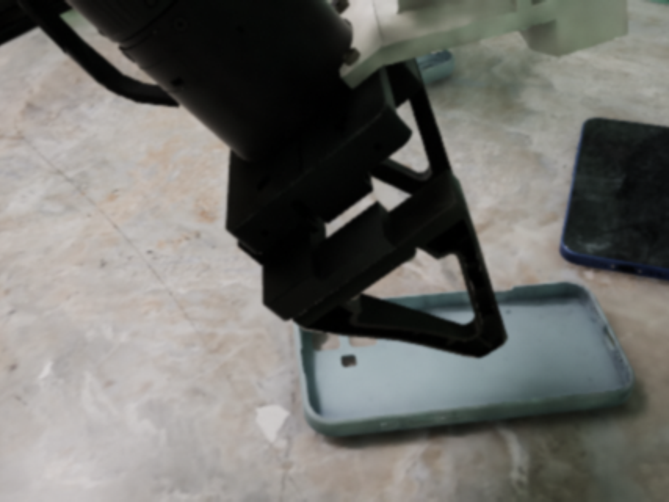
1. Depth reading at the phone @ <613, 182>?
0.501 m
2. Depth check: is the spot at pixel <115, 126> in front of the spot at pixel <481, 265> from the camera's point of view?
No
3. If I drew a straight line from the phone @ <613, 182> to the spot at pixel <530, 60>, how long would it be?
0.182 m
